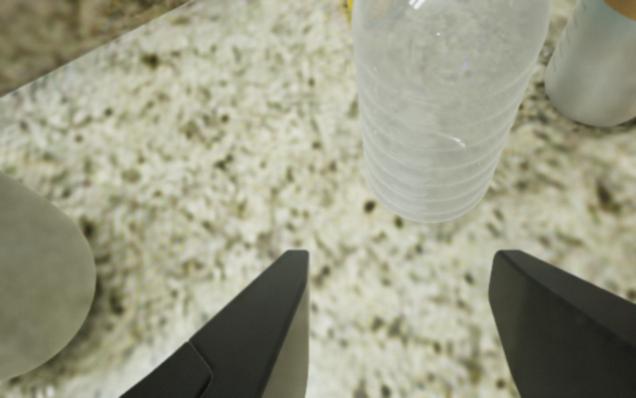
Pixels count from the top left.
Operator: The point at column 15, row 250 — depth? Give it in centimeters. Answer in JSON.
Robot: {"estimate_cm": 18.5}
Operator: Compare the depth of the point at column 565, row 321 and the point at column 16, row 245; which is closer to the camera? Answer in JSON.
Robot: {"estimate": "point at column 565, row 321"}
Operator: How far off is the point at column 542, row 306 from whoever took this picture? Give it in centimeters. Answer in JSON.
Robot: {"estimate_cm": 7.1}
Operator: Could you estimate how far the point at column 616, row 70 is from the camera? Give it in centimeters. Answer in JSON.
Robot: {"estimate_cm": 22.0}
